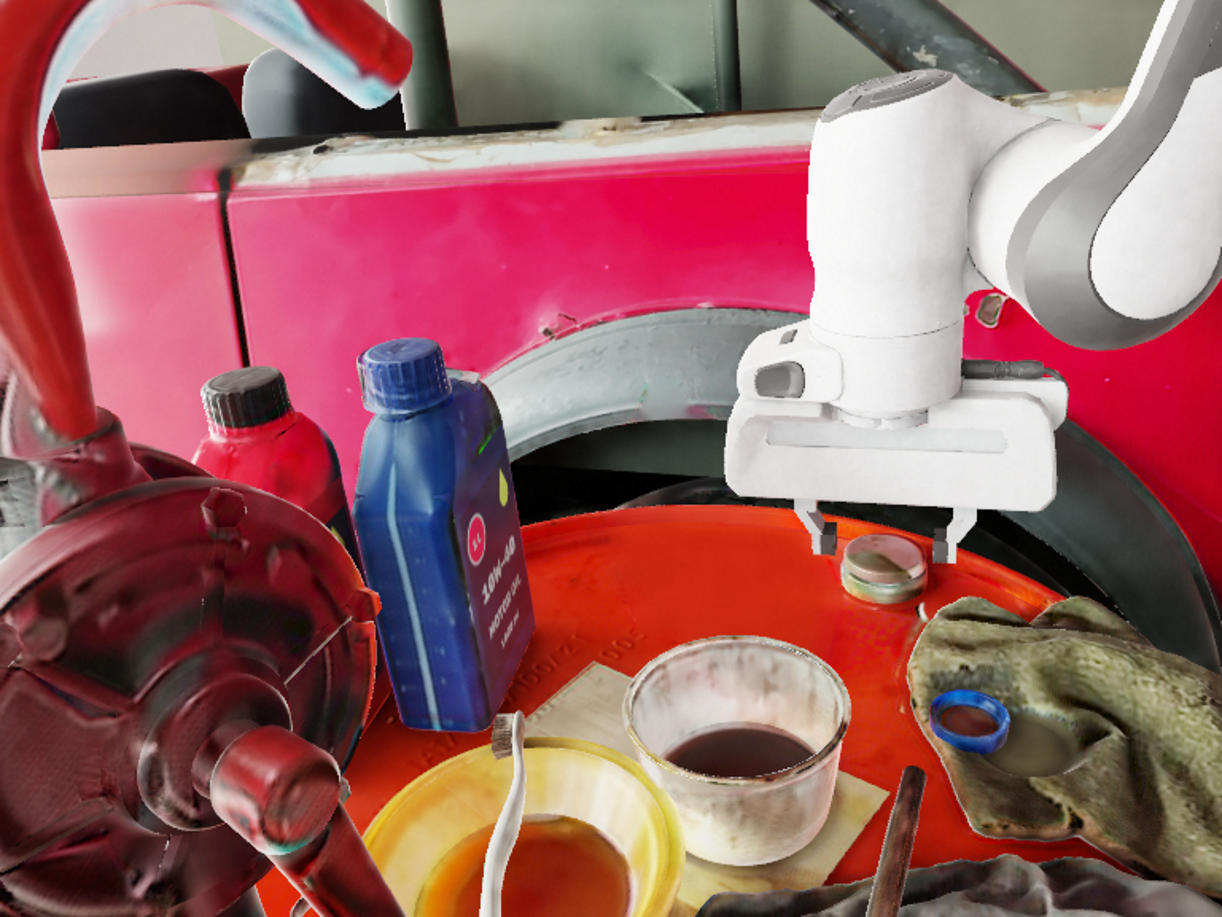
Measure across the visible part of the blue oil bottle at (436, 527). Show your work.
Actual size ≈ 19.2 cm
Edge pixels: (418, 411), (470, 732)
Size in pixels = √((470 - 418)² + (732 - 411)²) = 325 px
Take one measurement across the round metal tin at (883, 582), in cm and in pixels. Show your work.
Actual size ≈ 5.5 cm
Edge pixels: (842, 578), (925, 586)
Size in pixels = √((925 - 842)² + (586 - 578)²) = 83 px
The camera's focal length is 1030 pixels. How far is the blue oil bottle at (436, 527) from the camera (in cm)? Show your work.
Distance = focal length · actual size / size in pixels = 1030 · 19.2 / 325 = 60.8 cm
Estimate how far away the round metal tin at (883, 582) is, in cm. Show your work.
Distance = focal length · actual size / size in pixels = 1030 · 5.5 / 83 = 68.3 cm
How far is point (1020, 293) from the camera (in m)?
0.517
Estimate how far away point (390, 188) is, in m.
0.928
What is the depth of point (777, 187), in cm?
81.3
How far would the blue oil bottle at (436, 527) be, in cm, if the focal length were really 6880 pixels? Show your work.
Distance = focal length · actual size / size in pixels = 6880 · 19.2 / 325 = 406.4 cm
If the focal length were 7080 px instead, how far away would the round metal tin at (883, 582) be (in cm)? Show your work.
Distance = focal length · actual size / size in pixels = 7080 · 5.5 / 83 = 469.2 cm
